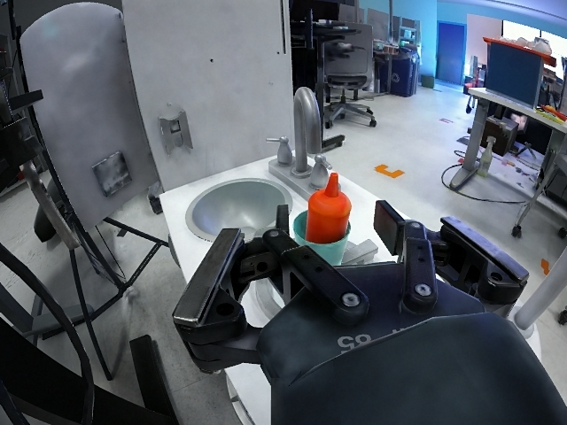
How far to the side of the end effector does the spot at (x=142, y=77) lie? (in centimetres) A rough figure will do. 25 centimetres to the left
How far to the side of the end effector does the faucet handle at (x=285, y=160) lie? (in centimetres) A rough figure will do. 3 centimetres to the left
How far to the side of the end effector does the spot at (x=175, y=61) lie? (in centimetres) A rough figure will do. 20 centimetres to the left
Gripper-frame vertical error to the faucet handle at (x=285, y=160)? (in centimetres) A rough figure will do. 3 centimetres down
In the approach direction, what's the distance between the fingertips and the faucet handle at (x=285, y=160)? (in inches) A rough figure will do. 11 inches
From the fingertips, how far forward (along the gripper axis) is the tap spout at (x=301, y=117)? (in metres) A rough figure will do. 0.23 metres
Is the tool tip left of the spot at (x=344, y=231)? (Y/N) Y
